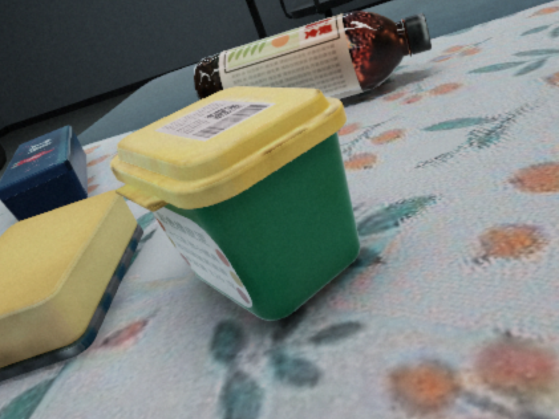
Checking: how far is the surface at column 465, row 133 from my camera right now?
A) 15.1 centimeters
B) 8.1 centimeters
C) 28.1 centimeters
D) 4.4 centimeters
C
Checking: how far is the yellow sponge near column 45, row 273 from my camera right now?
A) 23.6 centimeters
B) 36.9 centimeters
A
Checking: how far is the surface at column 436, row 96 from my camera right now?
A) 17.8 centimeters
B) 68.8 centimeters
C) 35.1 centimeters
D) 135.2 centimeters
C
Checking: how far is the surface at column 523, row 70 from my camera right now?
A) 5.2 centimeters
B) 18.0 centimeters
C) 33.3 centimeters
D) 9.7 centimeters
C
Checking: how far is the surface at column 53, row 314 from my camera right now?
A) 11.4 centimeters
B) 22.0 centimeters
B
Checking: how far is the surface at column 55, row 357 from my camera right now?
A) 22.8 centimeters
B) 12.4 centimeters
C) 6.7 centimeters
A
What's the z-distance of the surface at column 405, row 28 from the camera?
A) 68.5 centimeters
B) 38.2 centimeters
B
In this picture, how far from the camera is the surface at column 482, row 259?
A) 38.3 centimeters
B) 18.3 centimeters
B
